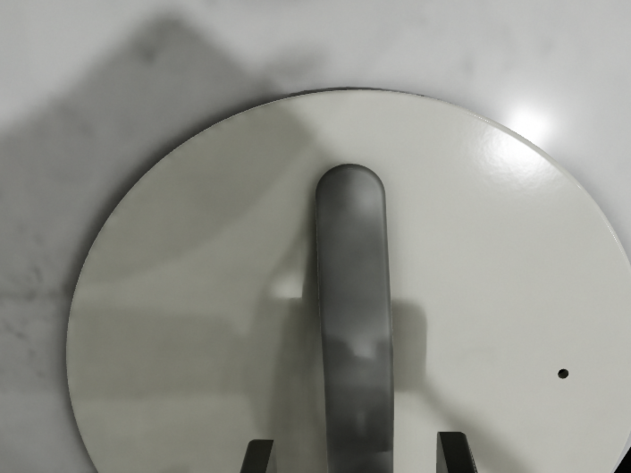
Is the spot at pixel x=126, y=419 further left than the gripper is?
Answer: yes
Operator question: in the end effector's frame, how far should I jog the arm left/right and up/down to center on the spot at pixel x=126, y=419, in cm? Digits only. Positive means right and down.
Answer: [-8.0, 1.6]
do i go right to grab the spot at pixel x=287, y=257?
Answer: no
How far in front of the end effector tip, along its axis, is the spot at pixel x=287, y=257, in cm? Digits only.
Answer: 4.5
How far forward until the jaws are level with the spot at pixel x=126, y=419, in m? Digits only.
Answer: 0.045
